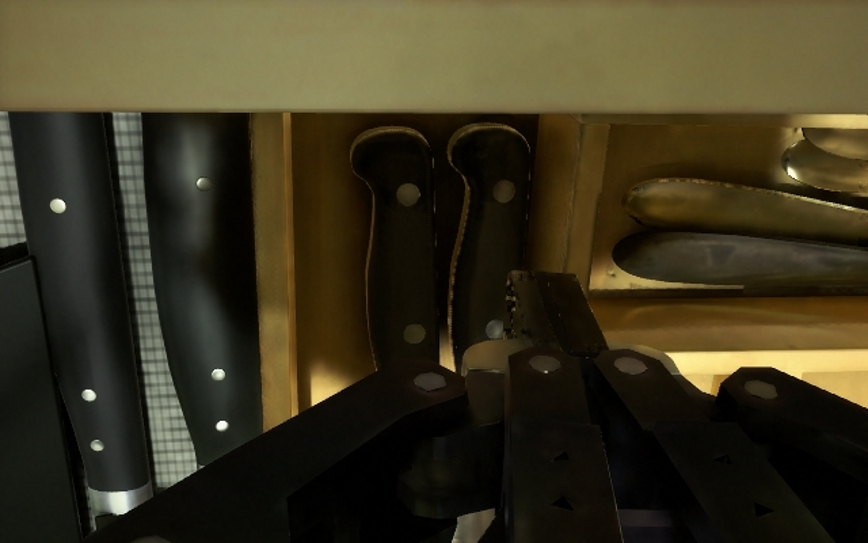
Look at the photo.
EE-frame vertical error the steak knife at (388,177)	1.6 cm up
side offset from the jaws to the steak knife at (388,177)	3.1 cm left
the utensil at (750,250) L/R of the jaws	right
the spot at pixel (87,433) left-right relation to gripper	left
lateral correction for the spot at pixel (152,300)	left
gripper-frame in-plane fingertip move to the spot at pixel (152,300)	9.8 cm left, 2.2 cm down
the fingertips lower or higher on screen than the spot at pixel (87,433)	higher
